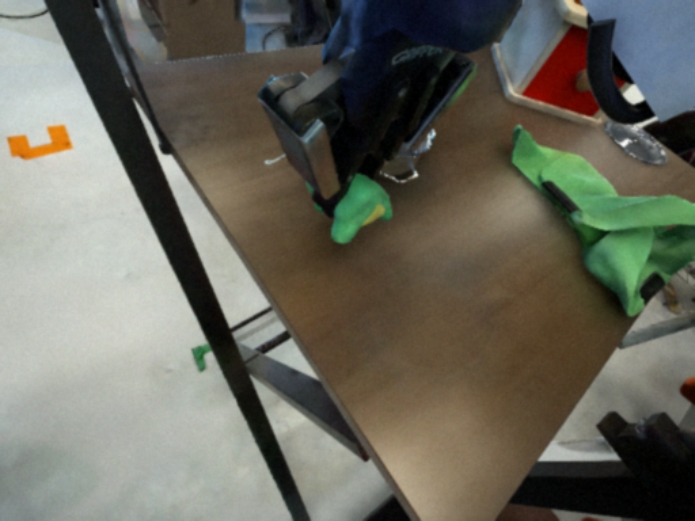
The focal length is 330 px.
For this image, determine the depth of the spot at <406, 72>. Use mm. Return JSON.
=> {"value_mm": 154}
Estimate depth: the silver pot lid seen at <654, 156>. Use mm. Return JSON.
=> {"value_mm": 473}
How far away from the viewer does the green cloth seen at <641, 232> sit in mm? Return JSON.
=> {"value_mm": 294}
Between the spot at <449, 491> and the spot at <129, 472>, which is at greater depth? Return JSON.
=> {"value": "spot at <129, 472>"}
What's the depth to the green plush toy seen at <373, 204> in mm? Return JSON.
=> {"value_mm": 217}
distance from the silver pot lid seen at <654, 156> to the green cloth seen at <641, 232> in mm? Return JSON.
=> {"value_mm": 280}
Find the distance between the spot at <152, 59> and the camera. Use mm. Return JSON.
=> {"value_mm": 1377}
